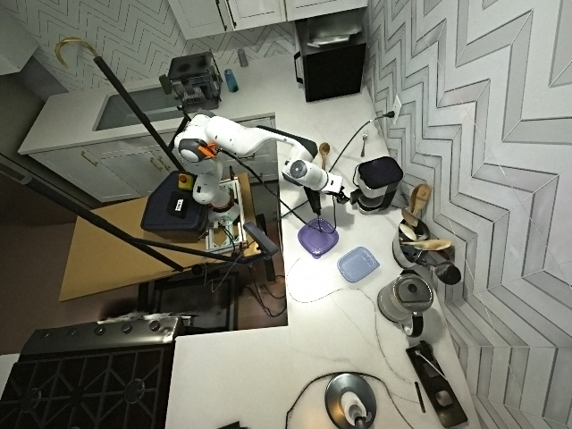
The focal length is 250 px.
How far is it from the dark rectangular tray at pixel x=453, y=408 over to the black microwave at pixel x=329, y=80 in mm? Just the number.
1666

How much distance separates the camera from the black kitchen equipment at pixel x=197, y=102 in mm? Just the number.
1795

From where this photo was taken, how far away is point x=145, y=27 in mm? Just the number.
1776

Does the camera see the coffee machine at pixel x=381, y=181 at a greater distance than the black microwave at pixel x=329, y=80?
no

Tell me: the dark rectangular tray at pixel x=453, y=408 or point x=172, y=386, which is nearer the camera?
dark rectangular tray at pixel x=453, y=408

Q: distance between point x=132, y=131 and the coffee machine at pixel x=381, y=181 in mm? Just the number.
1745

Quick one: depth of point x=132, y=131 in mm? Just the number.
1810

